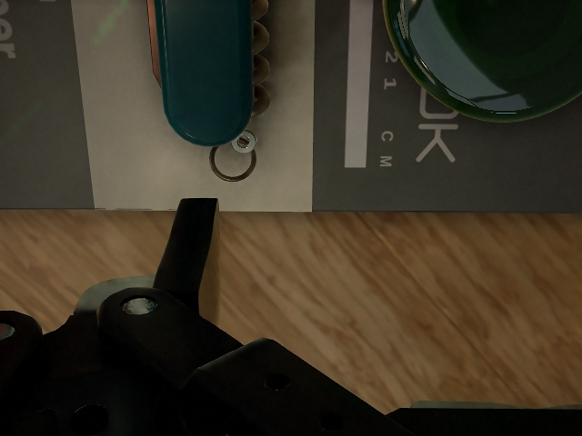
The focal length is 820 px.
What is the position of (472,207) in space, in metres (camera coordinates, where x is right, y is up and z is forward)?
(0.045, 0.003, 0.205)

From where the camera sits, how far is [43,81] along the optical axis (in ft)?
0.630

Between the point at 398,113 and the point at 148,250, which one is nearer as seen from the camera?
the point at 398,113

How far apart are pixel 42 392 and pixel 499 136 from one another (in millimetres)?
129

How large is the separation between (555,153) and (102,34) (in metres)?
0.110

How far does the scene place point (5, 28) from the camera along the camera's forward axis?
187 mm

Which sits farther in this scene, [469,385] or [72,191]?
[469,385]

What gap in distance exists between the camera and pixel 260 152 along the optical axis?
199 mm

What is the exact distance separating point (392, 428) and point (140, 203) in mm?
133

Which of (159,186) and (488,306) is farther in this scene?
(488,306)

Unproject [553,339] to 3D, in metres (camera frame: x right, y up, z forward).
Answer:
(0.073, -0.034, 0.230)

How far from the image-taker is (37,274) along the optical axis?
0.223 metres

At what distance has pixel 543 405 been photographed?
0.239 m

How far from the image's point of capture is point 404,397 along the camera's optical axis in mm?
239

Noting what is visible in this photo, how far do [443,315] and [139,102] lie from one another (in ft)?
0.328

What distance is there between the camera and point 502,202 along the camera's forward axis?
0.204m

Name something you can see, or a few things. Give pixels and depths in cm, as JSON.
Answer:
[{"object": "pocket knife", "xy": [225, 77], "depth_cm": 17.6}]

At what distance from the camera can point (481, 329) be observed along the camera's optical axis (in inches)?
8.99
